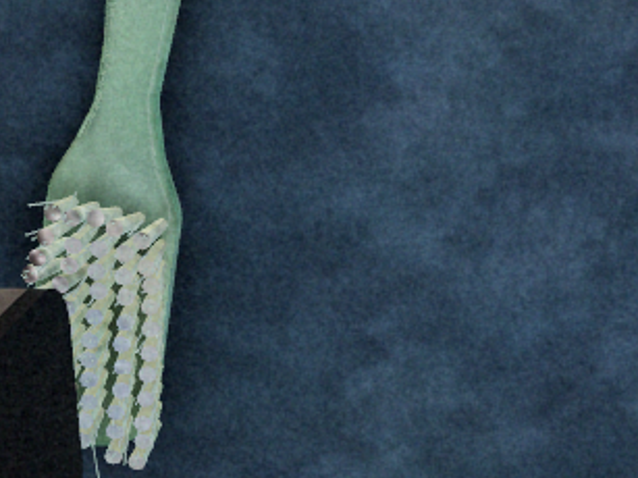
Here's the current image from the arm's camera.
**Which lies at a shorter distance from the camera: the green brush located at column 125, row 298 or the point at column 13, row 375?**
the point at column 13, row 375

**Measure the straight-line distance from the green brush located at column 125, row 298 to the point at column 13, row 375. I need it in mm.**
about 173 millimetres

**how far is it the point at column 597, row 65 to the point at column 481, row 343
I need it in mm.**
about 74 millimetres

**How far from the camera would you say the point at column 204, row 462 is? I need it in mm.**
about 291 millimetres

**please estimate depth for the point at column 481, row 343
I need it in mm.**
about 273 millimetres

**Need depth of the point at column 408, row 181 from the camera. I need it in mm.**
about 262 millimetres

**Estimate how far from the lens the point at column 578, row 298 is. I need it in mm.**
about 267 millimetres

**Can you tell how far the point at column 597, row 65 is from the camera? I need it in mm.**
about 248 millimetres

